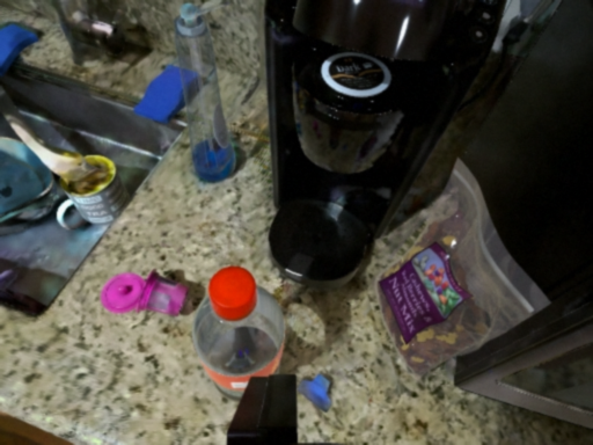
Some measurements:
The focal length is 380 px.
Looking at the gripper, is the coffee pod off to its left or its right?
Right.

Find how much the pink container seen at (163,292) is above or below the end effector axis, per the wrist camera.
Up 8 mm.

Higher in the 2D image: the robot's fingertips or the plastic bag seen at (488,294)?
The plastic bag seen at (488,294).

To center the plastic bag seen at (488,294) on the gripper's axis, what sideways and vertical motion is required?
Right 169 mm, then up 13 mm.

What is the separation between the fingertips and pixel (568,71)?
About 383 mm.

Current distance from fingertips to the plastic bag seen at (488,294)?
About 278 mm.

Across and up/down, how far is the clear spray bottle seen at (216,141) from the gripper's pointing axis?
Left 100 mm, then up 199 mm.

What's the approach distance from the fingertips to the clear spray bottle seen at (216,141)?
About 377 mm.

